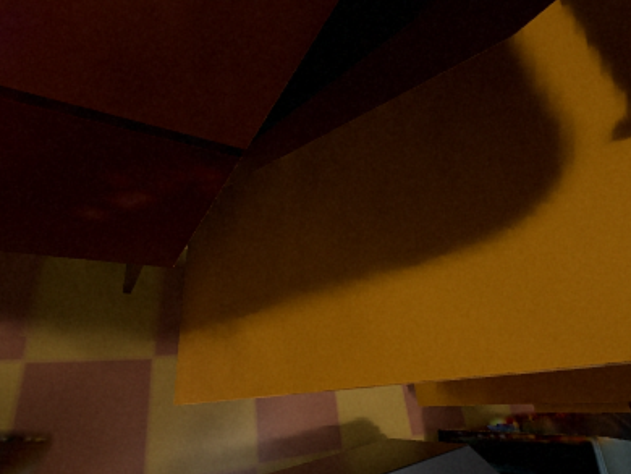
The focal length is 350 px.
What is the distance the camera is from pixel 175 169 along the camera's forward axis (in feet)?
0.37

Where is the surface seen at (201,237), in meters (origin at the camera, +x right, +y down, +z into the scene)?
(-0.235, -0.001, 0.682)

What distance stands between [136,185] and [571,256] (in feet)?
0.53

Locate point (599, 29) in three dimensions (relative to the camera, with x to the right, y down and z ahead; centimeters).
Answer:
(10.7, -8.0, 14.8)

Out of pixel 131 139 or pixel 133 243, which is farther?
pixel 133 243

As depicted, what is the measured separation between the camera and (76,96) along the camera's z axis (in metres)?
0.08

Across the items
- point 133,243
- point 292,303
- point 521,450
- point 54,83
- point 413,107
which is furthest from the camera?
point 521,450

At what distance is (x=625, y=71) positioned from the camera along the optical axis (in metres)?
0.14

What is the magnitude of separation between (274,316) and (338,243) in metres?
0.12

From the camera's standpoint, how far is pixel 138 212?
13.3 cm

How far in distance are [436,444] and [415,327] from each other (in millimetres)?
669

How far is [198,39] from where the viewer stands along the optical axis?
7.3cm

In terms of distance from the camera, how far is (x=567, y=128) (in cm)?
15.2

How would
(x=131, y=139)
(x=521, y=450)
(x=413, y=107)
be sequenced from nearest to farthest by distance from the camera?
(x=131, y=139) < (x=413, y=107) < (x=521, y=450)

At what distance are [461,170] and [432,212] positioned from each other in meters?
0.03

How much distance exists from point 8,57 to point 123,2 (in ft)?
0.10

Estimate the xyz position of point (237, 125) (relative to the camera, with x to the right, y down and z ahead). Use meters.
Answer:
(-0.023, -0.032, 0.098)

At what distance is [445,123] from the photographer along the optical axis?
20.4 centimetres

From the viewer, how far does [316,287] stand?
29.0cm

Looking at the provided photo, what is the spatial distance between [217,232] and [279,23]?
536 millimetres

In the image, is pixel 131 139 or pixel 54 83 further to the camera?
pixel 131 139

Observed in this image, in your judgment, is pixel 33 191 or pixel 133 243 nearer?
pixel 33 191

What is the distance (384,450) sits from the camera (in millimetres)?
737
